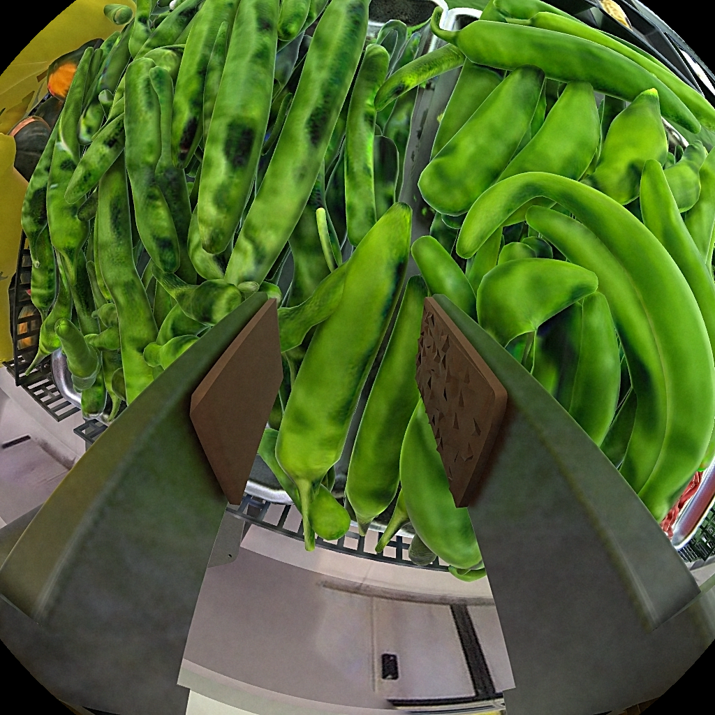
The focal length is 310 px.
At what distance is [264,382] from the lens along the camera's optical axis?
7.0cm

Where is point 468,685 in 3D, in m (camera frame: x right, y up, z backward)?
(0.388, -1.148, -0.612)

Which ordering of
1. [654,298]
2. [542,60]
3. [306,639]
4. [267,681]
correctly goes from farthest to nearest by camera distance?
[306,639]
[267,681]
[542,60]
[654,298]

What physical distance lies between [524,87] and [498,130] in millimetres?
48

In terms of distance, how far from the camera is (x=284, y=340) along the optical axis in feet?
0.516

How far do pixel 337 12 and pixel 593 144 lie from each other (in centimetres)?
18.5

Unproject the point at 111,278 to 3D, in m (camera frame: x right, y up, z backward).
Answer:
(-0.193, 0.062, -0.188)

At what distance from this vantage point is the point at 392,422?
18.0cm

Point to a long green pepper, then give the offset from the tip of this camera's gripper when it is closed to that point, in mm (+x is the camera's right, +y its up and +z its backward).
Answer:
(223, 187), offset (-68, 84, -51)

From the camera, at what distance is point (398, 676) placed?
0.652m

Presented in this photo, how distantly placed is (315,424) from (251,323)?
12.0cm

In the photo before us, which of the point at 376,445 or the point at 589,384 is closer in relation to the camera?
the point at 589,384

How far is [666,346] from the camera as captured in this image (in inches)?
3.96

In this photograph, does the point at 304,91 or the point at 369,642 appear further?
the point at 369,642

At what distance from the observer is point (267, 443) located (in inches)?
8.71

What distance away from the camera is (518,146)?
0.540 feet

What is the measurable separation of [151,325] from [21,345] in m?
0.335

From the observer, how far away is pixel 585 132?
130mm
